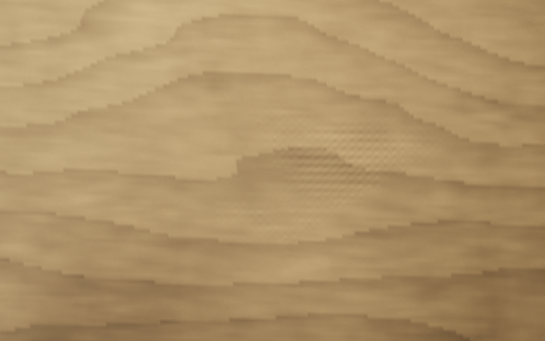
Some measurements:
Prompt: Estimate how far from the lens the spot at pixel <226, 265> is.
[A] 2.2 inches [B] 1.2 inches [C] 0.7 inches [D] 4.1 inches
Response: [D]

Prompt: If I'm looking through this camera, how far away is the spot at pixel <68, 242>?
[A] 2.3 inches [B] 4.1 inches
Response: [B]

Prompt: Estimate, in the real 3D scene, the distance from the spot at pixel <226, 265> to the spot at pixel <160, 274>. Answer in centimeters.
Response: 0.8 centimeters

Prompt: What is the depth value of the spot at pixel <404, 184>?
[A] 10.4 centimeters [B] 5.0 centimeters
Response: [A]

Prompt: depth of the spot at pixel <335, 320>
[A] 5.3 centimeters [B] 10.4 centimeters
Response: [B]

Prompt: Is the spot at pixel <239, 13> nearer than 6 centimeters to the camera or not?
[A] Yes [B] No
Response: [B]

